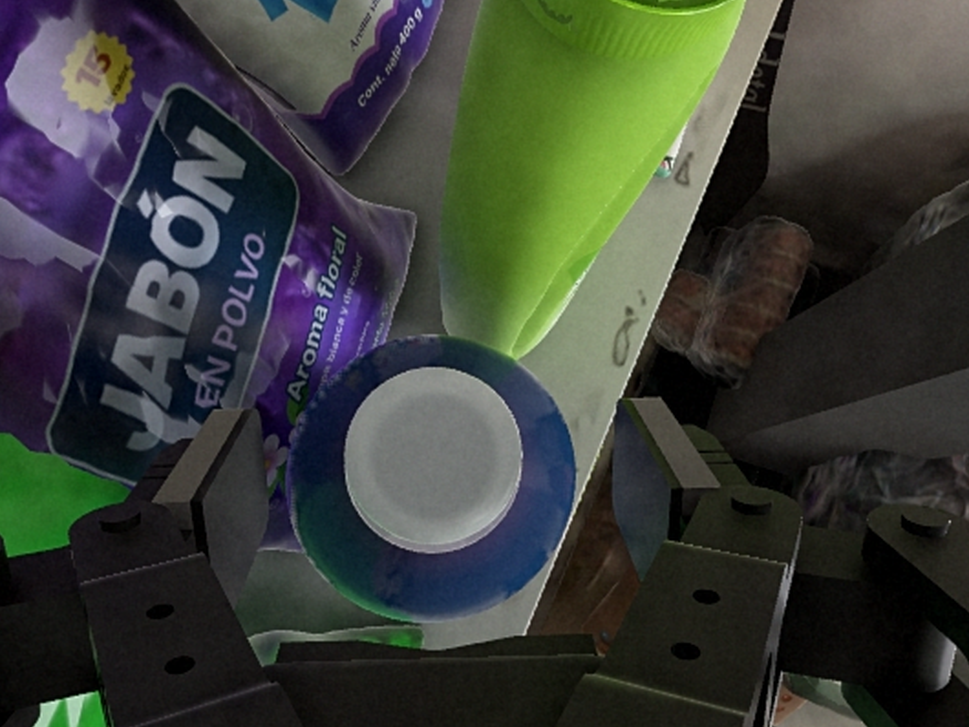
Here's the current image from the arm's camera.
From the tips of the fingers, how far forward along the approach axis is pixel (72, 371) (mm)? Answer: 130 millimeters
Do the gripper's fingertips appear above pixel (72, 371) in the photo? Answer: No
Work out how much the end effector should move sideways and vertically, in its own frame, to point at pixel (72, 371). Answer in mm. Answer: Left: 115 millimeters, down: 28 millimeters
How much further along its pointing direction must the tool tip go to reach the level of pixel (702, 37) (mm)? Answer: 69 millimeters
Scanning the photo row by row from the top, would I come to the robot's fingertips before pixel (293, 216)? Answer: No
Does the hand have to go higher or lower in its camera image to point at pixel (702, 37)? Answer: Up
